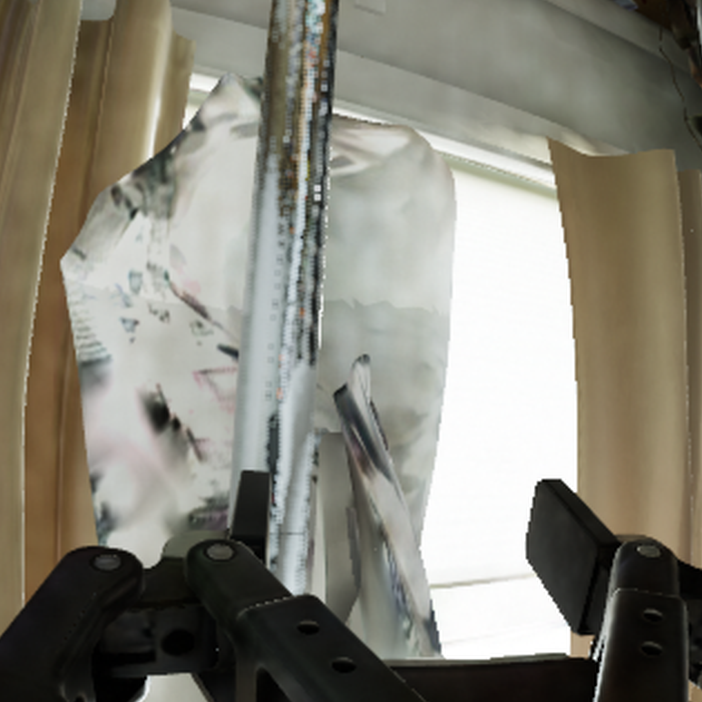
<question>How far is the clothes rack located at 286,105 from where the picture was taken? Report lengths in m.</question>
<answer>0.216m.</answer>
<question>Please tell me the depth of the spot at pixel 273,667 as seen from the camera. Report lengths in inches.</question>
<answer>3.3in.</answer>
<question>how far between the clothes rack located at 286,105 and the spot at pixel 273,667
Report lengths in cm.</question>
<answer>18.0cm.</answer>
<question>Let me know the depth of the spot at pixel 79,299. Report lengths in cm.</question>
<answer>23.4cm.</answer>
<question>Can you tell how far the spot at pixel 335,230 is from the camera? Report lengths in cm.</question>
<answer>26.2cm.</answer>
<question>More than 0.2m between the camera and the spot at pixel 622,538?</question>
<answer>Nope.</answer>
